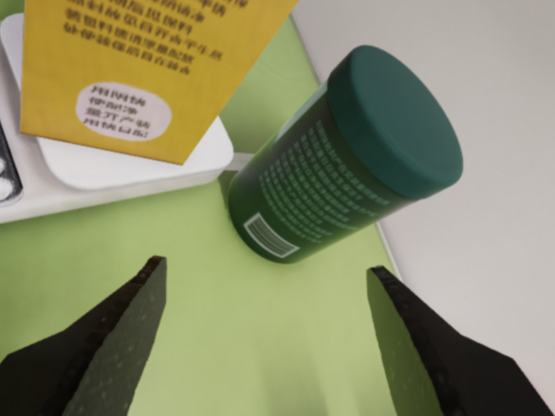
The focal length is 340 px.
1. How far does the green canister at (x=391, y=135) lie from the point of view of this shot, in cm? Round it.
18 centimeters
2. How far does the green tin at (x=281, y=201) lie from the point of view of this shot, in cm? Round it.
24 centimeters
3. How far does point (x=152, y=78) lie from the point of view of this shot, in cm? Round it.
17 centimeters
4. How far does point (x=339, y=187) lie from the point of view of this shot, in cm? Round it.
21 centimeters
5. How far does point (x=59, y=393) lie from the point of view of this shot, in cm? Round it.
5 centimeters
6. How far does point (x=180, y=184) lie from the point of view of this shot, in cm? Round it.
26 centimeters
